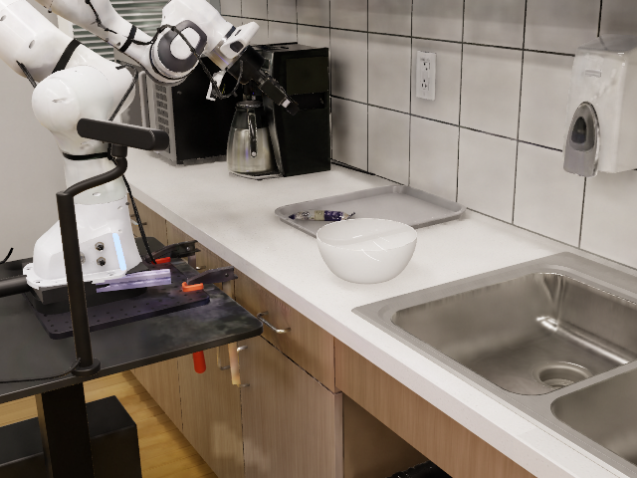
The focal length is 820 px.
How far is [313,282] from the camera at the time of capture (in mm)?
1625

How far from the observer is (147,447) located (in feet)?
8.491

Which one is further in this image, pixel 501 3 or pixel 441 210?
pixel 441 210

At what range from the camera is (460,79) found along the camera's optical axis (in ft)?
6.568

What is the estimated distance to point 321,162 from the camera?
2436mm

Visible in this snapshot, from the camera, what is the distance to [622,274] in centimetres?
162.5

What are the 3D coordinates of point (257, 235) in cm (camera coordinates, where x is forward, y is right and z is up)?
(190.4, -14.2, 0.8)

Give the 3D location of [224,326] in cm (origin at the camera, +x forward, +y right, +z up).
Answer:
(147.5, -16.9, -15.6)

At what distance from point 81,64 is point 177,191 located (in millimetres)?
801

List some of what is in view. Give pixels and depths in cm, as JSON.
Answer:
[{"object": "grey dispenser panel", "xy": [576, 156], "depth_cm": 158.7}, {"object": "low door", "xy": [162, 377], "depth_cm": 254.7}, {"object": "steel coffee carafe", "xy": [252, 144], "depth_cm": 229.9}, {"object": "translucent bowl", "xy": [354, 258], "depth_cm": 153.8}]

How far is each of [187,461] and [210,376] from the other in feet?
1.572

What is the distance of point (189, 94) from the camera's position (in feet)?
8.131

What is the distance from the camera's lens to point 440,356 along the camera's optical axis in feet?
4.293

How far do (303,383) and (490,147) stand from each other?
28.50 inches

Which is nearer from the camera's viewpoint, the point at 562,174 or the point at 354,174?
the point at 562,174

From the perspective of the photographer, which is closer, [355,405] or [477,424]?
[477,424]

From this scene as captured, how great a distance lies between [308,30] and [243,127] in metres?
0.441

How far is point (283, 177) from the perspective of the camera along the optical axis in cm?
239.7
